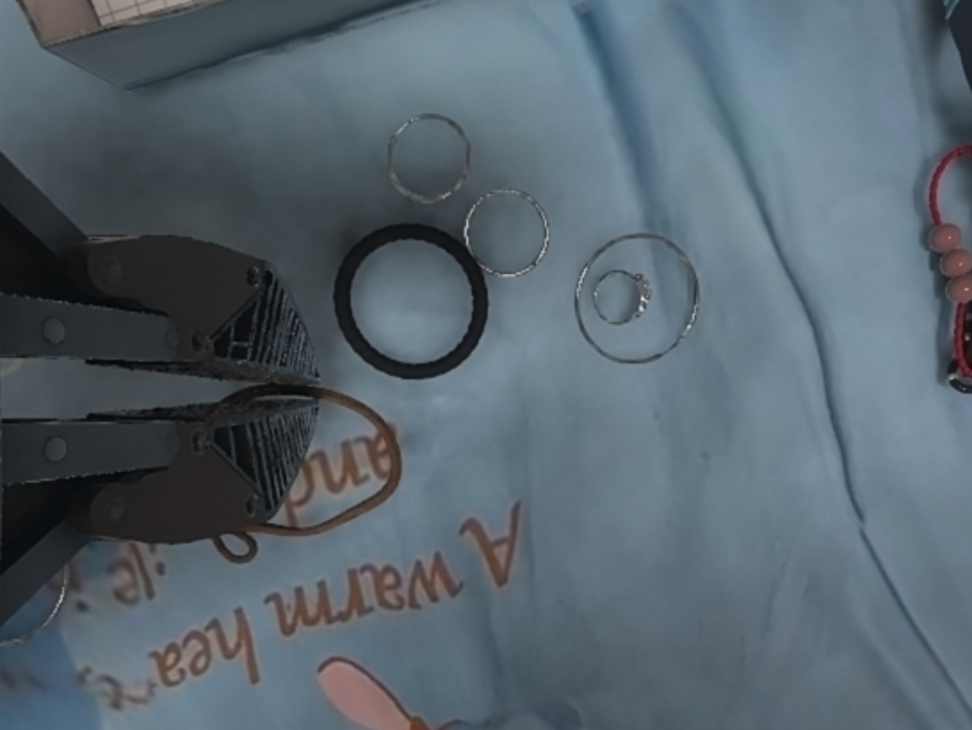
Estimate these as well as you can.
Estimate the black hair tie near (344, 298)'s real width, not how big it looks in the image. Give it in mm. Looks like 55 millimetres.
what is distance of the brown hair tie near (251, 394) to the camera
Give it in mm. It's 194 millimetres away.
please estimate depth for the red beaded cord near (946, 239)
Give it in mm. It's about 203 millimetres away.
Give me the direct distance from the red beaded cord near (946, 239) to the black hair tie near (344, 298). Give it in mm. About 200 millimetres, straight-line.
